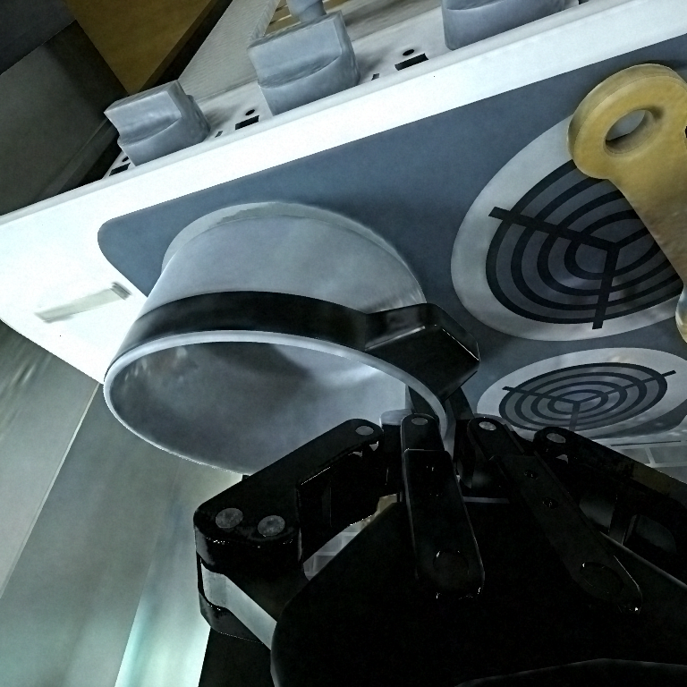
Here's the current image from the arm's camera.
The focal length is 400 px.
pixel (563,643) camera distance ... 62 millimetres
range to the grey pot at (201,388) ... 198 millimetres
proximity winner pixel (446,12) vs pixel (340,566) ... Pixel (340,566)
viewer distance to pixel (479,569) ... 67 millimetres
real distance pixel (328,578) to the grey pot at (201,388) ... 144 millimetres
